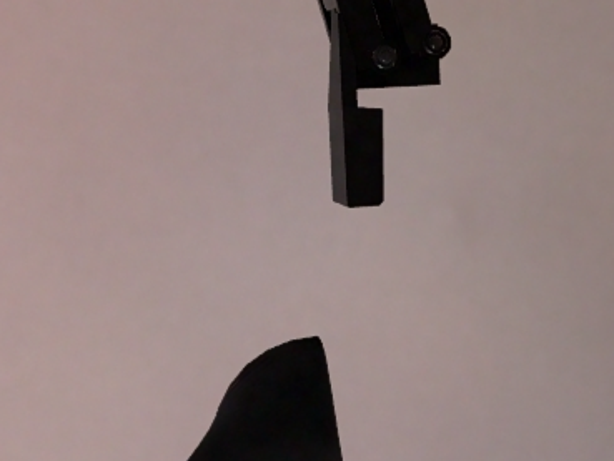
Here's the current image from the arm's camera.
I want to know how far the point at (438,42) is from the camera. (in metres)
About 0.211 metres from the camera.
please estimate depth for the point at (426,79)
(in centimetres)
Its depth is about 21.7 centimetres.
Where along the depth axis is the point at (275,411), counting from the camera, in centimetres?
I'd say 25.2 centimetres.
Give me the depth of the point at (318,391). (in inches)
10.3 inches from the camera.
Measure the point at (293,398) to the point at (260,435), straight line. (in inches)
The distance is about 0.7 inches.
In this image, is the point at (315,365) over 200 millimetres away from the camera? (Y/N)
Y
